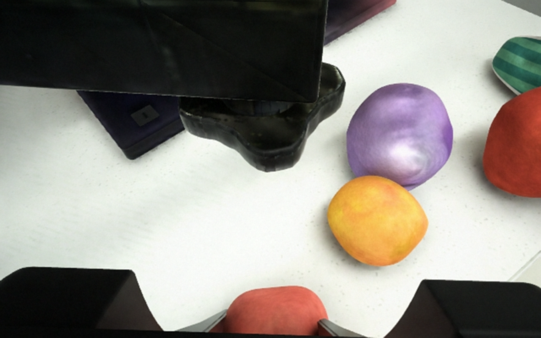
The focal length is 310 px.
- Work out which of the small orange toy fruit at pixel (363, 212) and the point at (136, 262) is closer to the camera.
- the small orange toy fruit at pixel (363, 212)
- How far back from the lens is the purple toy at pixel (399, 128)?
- ~17.9 centimetres
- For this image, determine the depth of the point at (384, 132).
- ~18.3 centimetres
